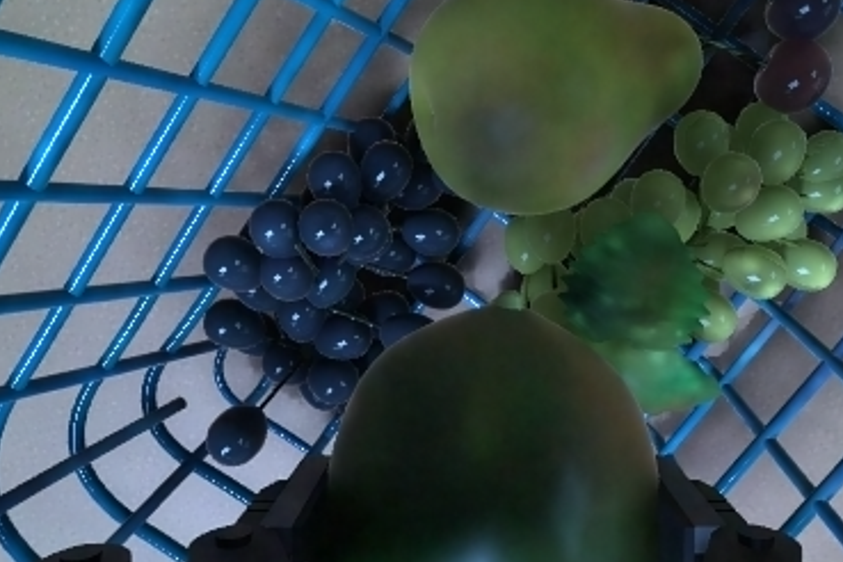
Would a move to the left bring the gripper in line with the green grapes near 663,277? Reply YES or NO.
NO.

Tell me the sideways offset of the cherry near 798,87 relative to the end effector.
Right: 9 cm.

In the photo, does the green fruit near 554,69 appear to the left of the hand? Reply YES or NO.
NO.

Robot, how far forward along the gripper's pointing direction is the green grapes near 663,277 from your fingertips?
Approx. 6 cm.

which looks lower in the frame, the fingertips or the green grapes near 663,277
The fingertips.

